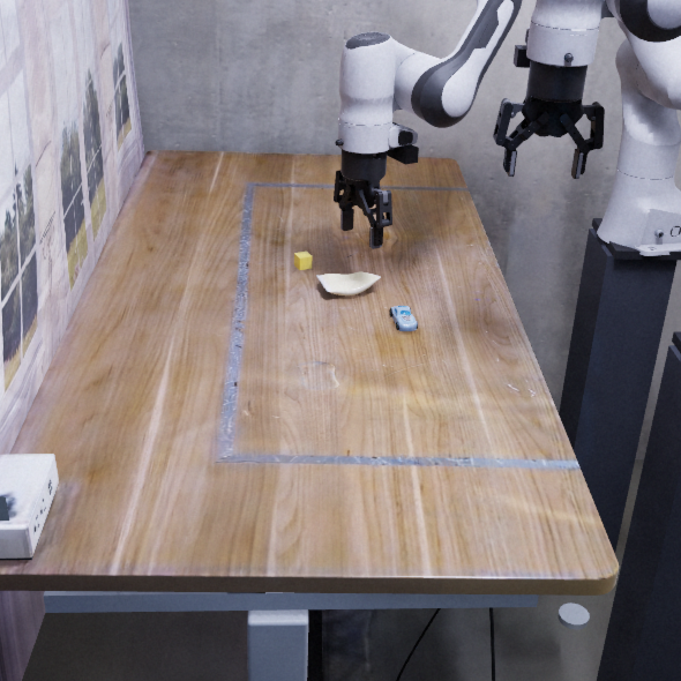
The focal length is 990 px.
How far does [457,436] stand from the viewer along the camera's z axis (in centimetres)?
134.6

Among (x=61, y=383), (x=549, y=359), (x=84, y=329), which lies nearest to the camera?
(x=61, y=383)

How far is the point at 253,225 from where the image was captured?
6.507 ft

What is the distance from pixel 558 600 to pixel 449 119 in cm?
127.1

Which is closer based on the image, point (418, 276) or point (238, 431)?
point (238, 431)

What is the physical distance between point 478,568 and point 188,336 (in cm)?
65.6

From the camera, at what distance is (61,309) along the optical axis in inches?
60.89

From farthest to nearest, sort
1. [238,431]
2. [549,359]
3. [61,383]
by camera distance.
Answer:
[549,359] > [61,383] > [238,431]

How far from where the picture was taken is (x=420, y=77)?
1.528m

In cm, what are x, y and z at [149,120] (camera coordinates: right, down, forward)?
(-45.1, -52.0, 235.8)

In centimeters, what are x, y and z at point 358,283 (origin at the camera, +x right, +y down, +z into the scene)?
(3.1, -9.9, 171.8)

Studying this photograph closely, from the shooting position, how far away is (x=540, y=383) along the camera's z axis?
58.18 inches

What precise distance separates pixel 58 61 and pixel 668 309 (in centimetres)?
176.0

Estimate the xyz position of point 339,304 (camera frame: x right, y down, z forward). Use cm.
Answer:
(-0.1, -6.2, 168.9)

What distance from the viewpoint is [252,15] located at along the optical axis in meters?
2.252

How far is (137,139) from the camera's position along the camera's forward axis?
2250 mm

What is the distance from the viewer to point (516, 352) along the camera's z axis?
156.0 centimetres

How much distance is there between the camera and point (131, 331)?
1577 millimetres

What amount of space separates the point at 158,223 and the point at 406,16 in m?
0.772

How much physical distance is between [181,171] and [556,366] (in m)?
1.133

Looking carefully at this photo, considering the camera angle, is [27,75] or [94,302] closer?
[27,75]

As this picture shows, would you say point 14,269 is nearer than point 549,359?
Yes

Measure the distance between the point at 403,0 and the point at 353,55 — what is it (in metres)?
0.795
